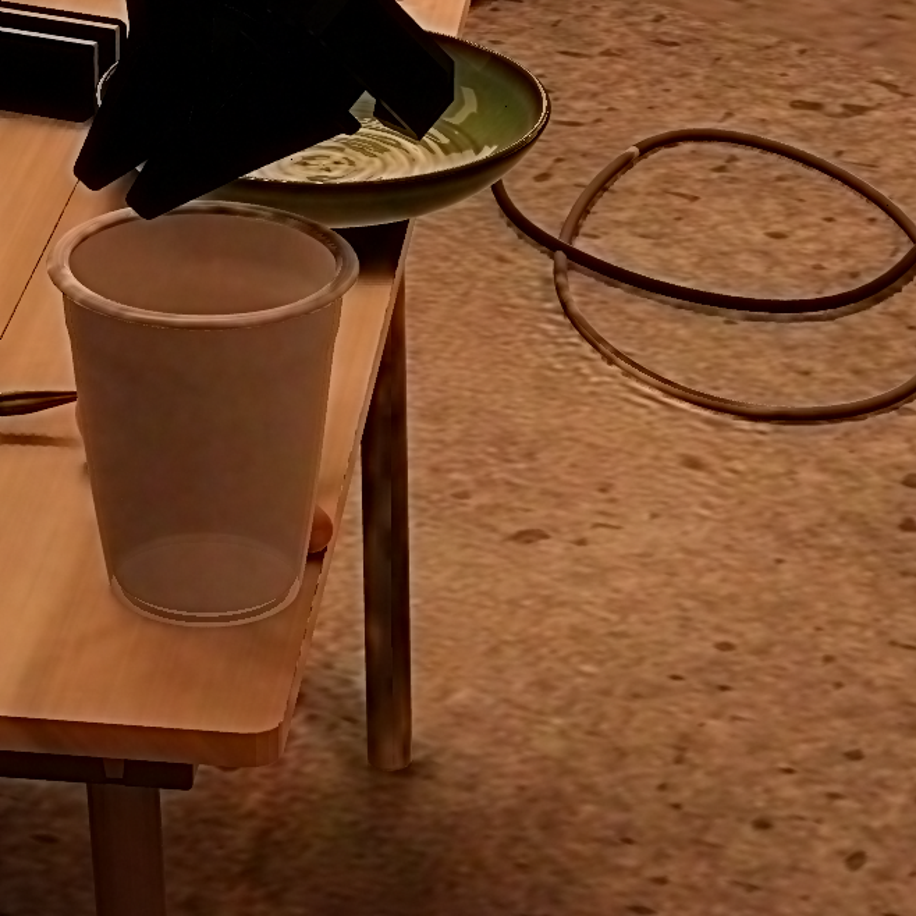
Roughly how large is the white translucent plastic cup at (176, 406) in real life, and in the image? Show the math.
Real size ≈ 14.5 cm
Endpoints: (139, 613), (214, 200)
Size in pixels = √((214 − 139)² + (613 − 200)²) = 420 px
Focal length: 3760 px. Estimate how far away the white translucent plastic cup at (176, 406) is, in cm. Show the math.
Distance from the camera = focal length × real size ÷ size in pixels = 3760 × 14.5 ÷ 420 = 129.8 cm
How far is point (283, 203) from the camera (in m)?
1.550
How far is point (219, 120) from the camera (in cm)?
126.2
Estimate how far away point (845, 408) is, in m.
2.493
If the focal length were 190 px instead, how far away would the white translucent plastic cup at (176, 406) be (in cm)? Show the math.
Distance from the camera = focal length × real size ÷ size in pixels = 190 × 14.5 ÷ 420 = 6.6 cm
